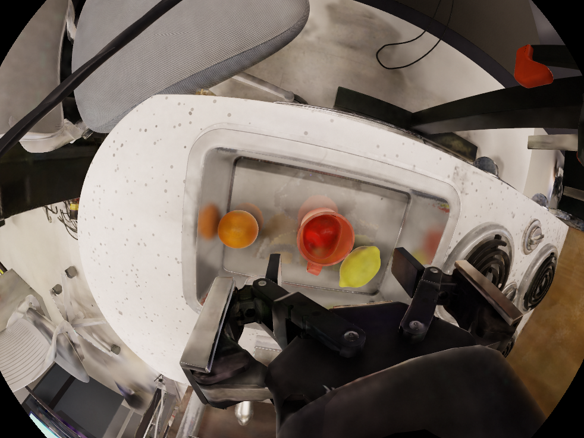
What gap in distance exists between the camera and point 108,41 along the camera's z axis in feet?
0.669

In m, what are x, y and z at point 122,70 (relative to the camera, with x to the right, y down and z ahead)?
(-0.261, -0.231, 0.224)

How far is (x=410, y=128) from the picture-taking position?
2.068ft

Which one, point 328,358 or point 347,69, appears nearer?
point 328,358

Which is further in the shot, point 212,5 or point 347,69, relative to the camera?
point 347,69

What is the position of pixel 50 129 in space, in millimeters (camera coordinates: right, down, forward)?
(-358, -134, 173)

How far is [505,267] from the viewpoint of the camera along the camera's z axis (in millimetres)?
183

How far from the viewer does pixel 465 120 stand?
377 millimetres

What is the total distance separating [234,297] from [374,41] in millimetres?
878

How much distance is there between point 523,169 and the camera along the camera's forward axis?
0.688 metres

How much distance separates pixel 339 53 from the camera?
1.976 feet

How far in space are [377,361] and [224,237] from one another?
18.5cm

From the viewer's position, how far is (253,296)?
0.109 metres

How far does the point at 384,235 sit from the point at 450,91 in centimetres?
80.2

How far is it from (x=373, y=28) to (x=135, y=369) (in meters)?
2.342

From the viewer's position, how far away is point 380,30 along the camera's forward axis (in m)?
0.564

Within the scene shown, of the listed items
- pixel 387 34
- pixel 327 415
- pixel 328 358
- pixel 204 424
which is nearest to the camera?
pixel 327 415
